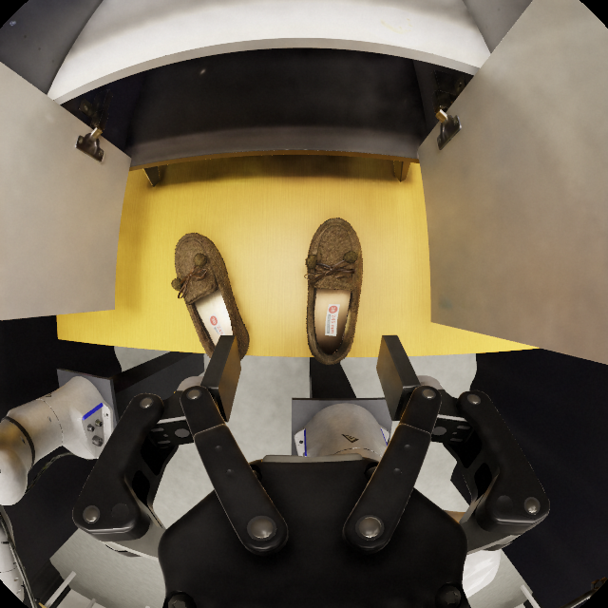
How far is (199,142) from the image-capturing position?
378 mm

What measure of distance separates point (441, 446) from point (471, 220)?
1448mm

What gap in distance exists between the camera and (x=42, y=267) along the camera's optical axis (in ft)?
0.750

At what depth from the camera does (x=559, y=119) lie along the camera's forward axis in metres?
0.106

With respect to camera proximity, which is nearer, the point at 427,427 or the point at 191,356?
the point at 427,427

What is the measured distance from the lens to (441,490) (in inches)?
50.49

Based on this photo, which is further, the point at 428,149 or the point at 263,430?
the point at 263,430

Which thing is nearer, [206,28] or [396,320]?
[206,28]

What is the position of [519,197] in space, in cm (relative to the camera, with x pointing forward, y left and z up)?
(17.4, -17.7, 8.8)

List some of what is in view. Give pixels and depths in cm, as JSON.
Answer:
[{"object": "brown fuzzy shoe", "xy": [326, 324], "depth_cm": 48.0}]

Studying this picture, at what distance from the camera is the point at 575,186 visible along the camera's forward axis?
112mm

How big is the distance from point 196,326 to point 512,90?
0.516 m

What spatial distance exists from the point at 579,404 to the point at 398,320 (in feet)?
2.449

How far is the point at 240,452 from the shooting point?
0.071 metres

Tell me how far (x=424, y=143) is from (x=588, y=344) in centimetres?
34.5

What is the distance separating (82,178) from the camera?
27.3 cm

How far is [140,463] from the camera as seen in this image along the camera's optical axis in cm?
7.3

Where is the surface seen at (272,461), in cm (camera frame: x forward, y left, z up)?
(7.6, 1.0, -4.7)
